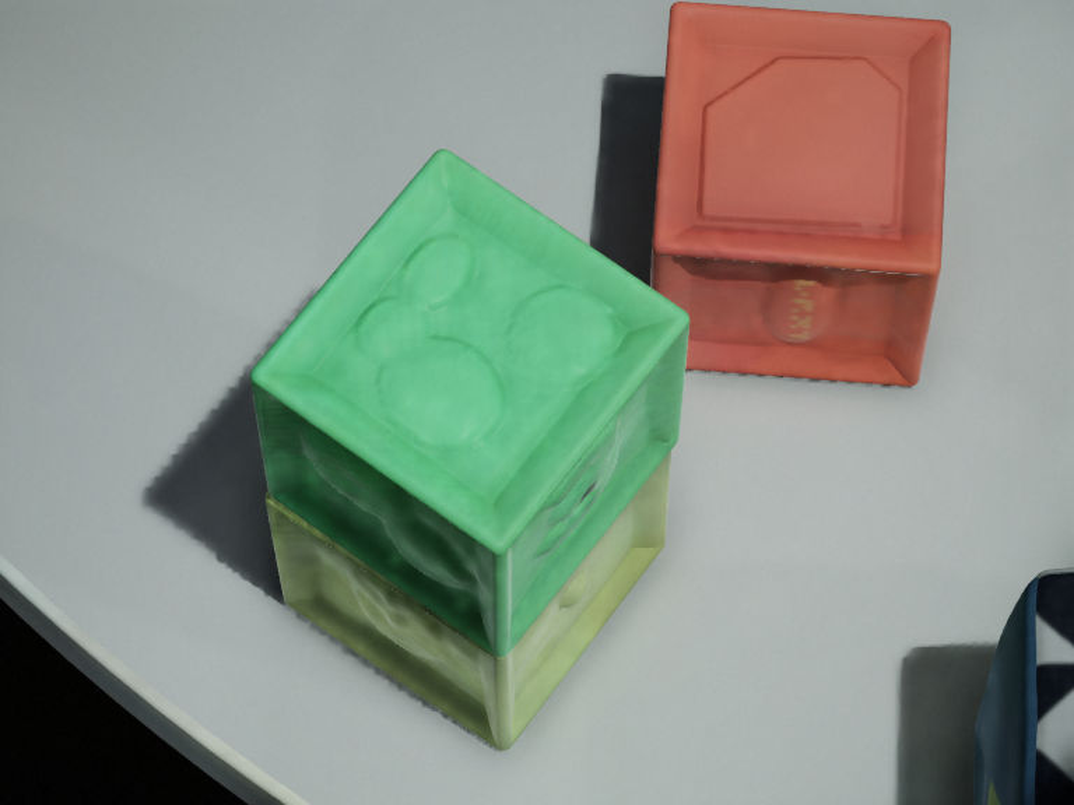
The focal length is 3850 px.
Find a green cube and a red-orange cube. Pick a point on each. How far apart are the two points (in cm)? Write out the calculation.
Green cube: pixel (425, 387), depth ≈ 64.4 cm
Red-orange cube: pixel (848, 204), depth ≈ 71.8 cm
Offset in the image plane ≈ 8.4 cm
Depth offset = 71.8 - 64.4 = 7.4 cm
Total distance = √(offset in the image plane² + depth offset²) = √(8.4² + 7.4²) = 11.2 cm
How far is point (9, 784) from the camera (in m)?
1.502
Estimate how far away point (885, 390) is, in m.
0.758
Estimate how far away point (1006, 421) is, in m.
0.756
